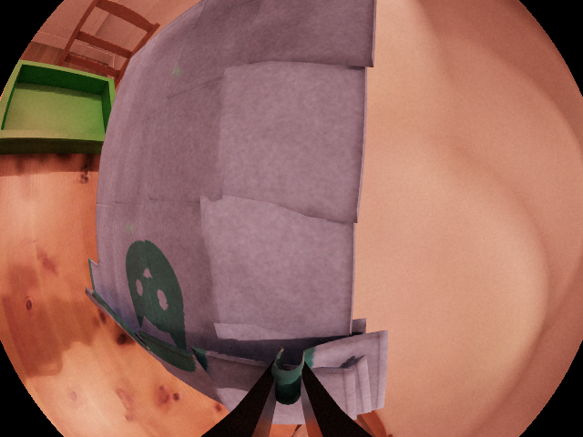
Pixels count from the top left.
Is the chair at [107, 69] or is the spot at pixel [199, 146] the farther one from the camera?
The chair at [107, 69] lies farther out.
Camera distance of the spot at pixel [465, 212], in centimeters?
I'd say 45.2 centimeters.
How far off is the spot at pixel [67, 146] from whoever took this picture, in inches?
11.1 inches, roughly.
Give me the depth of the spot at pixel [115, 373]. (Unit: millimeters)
About 217 millimeters.
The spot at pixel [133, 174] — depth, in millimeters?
The depth is 152 millimeters.
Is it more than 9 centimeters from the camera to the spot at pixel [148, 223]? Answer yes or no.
Yes
